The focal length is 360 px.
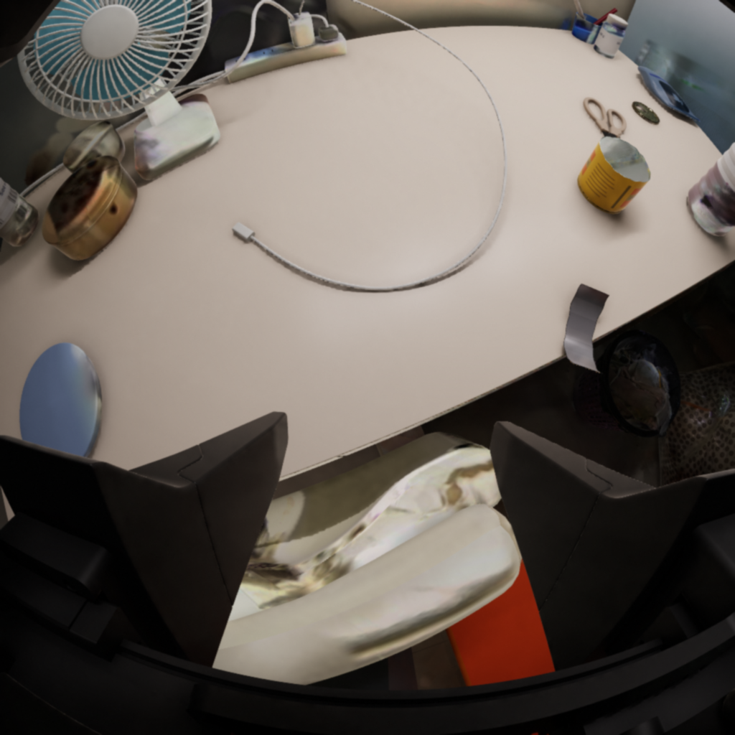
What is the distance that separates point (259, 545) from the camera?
1.128ft

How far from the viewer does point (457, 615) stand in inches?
8.74

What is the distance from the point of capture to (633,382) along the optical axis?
746mm

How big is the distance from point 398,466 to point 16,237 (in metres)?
0.595

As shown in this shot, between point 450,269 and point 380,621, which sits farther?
point 450,269

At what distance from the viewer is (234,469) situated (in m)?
0.070

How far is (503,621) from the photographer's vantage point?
1.586ft

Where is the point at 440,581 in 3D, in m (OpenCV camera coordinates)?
(0.053, 0.155, 0.230)

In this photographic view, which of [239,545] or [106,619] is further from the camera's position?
[239,545]

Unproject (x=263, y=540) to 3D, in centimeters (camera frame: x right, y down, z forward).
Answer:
(-11.2, 18.6, 35.1)

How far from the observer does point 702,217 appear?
29.2 centimetres

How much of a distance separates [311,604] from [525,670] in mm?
530

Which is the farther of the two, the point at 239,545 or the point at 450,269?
the point at 450,269

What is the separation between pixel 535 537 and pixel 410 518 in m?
0.236

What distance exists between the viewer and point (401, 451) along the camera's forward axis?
1.322ft

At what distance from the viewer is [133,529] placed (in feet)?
0.128

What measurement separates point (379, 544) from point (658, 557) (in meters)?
0.280
